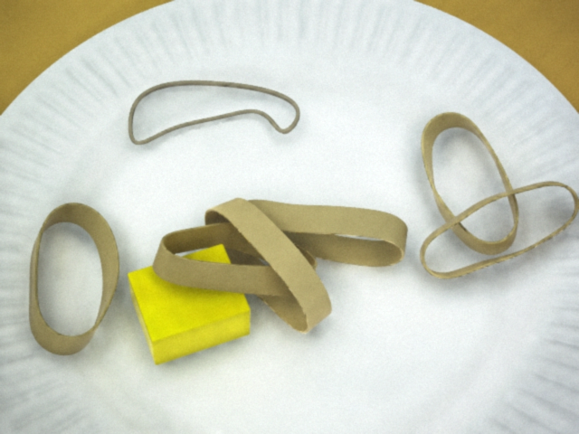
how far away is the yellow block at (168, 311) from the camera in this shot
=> Approx. 33.9 cm
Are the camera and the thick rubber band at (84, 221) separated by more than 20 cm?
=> Yes
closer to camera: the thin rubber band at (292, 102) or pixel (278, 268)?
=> Pixel (278, 268)
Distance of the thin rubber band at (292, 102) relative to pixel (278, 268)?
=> Approx. 8.9 cm
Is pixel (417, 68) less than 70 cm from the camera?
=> Yes
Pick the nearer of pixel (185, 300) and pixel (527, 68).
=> Pixel (185, 300)
